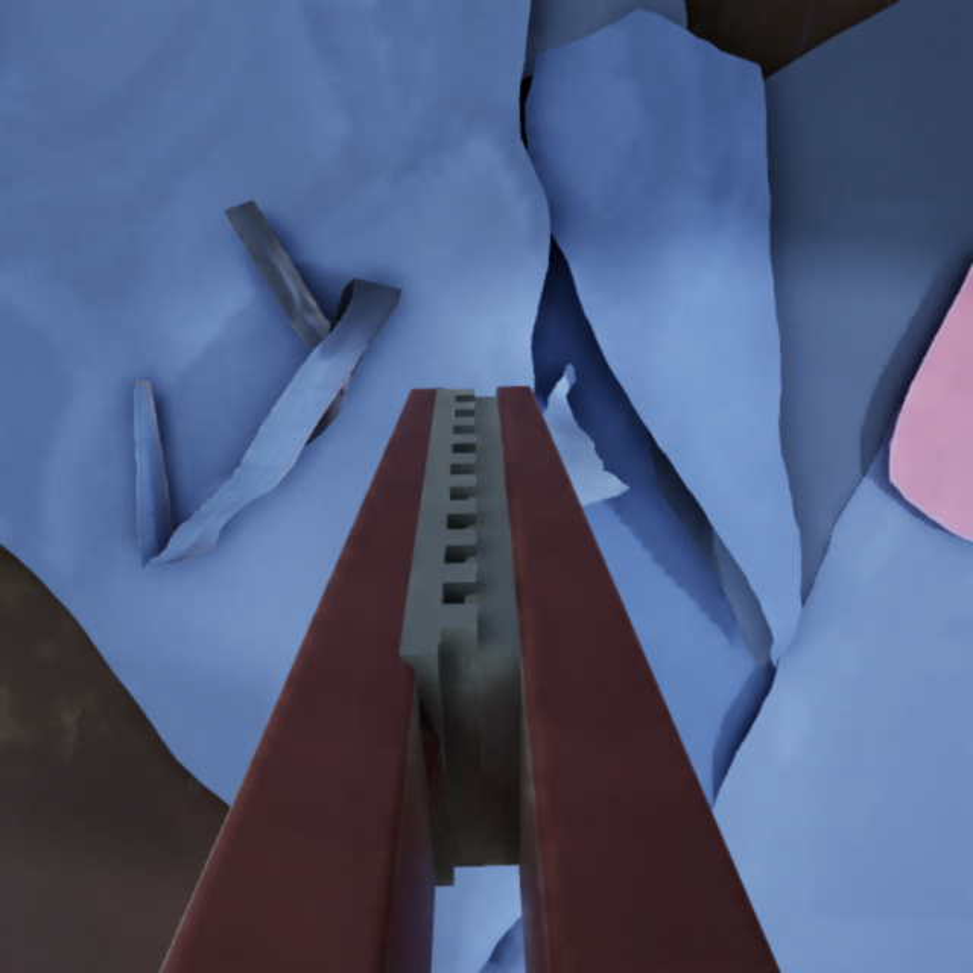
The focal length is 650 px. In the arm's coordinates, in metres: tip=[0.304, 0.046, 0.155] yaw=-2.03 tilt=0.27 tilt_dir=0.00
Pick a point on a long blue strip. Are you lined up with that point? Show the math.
Long blue strip: at (368, 307)
Spot straight below the gripper: (528, 371)
Gap right in the image ≈ -0.050 m
Gap up in the image ≈ 0.021 m
Image right, in the arm's axes = (cos(yaw), sin(yaw)) = (cos(-2.03), sin(-2.03)) = (-0.443, -0.896)
Image up, in the arm's axes = (-sin(yaw), cos(yaw)) = (0.896, -0.443)
Move = gap right · image right + gap up · image up = -0.050 · (-0.443, -0.896) + 0.021 · (0.896, -0.443) = (0.041, 0.035) m
Target = tip + move = (0.304, 0.046) + (0.041, 0.035) = (0.345, 0.081) m
Distance to move = √(0.041² + 0.035²) = 0.054 m
Lined up (within 0.02 m)? 0.054 ≥ 0.02, so no
